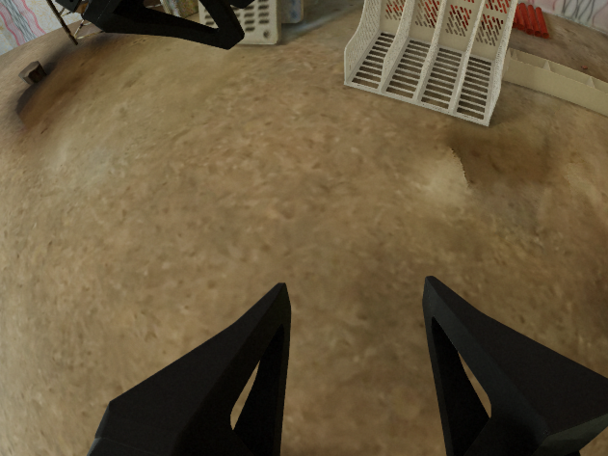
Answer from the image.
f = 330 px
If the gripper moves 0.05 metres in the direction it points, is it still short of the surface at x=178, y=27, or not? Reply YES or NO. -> YES
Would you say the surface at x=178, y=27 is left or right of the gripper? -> left
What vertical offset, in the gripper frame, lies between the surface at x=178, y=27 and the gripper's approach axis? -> 0.10 metres up
